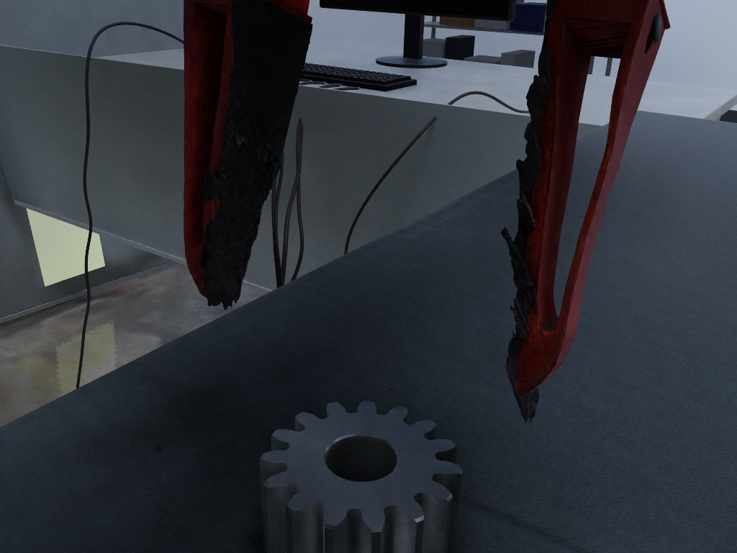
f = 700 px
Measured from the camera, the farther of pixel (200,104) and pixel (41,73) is pixel (41,73).
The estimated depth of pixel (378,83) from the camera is 154 centimeters.
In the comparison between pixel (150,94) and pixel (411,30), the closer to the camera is pixel (150,94).
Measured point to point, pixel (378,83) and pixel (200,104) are 145 centimeters apart.
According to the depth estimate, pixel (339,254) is 127 centimeters from the camera.
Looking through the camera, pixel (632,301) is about 28 centimeters away.
